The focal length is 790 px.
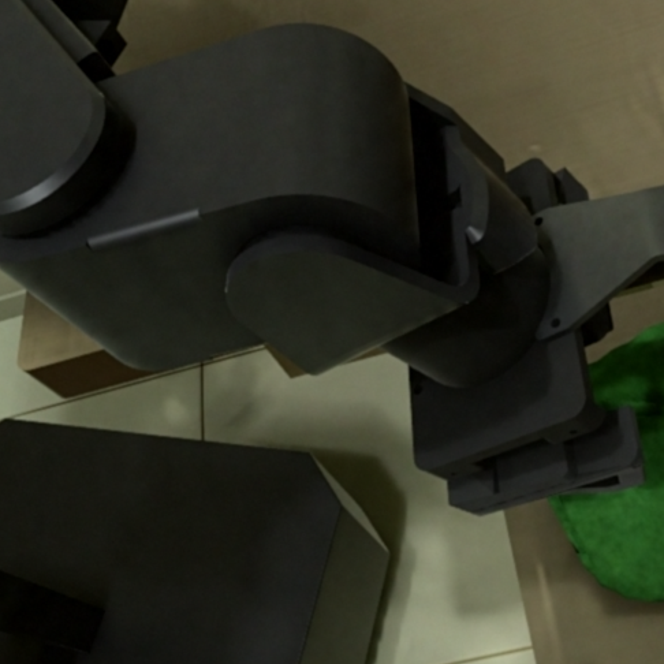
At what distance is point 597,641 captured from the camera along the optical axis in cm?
36.3

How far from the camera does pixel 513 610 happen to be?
3.404ft

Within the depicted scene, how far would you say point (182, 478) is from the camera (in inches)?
40.43

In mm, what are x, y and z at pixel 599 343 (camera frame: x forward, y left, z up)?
(449, -158, -7)

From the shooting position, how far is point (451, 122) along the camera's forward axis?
23.5 centimetres

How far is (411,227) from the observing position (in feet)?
0.633

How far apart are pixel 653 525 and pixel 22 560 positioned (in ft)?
2.943

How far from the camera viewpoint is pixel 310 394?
4.406 ft

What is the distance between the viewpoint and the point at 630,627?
1.186 feet

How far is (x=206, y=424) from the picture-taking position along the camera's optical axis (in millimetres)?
1383

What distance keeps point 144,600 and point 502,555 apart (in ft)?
1.582

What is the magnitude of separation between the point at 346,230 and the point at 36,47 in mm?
101

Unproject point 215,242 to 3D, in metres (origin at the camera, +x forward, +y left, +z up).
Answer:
(0.192, 0.027, 0.021)

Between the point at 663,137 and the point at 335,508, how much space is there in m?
0.632

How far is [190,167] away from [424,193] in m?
0.071

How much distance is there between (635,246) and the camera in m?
0.226

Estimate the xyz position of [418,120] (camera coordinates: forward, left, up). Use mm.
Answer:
(235, -26, 61)

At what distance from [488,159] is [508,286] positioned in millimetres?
43
